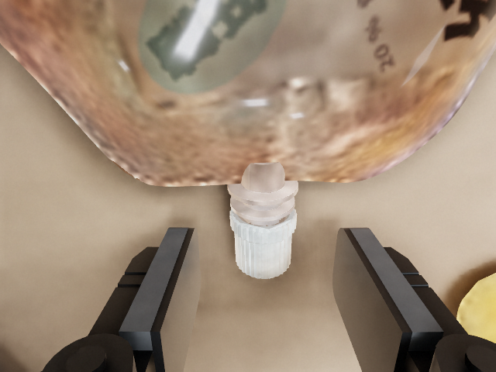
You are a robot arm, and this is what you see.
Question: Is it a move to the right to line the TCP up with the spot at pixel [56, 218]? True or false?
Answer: False

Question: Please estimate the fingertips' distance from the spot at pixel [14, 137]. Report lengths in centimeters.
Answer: The gap is 7.9 centimeters.

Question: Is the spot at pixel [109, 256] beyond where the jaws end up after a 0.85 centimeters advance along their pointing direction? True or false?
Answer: True

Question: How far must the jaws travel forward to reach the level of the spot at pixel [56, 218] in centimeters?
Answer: Around 2.0 centimeters to go.

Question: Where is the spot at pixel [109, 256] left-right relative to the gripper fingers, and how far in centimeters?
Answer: Estimate: 5.0 centimeters left.

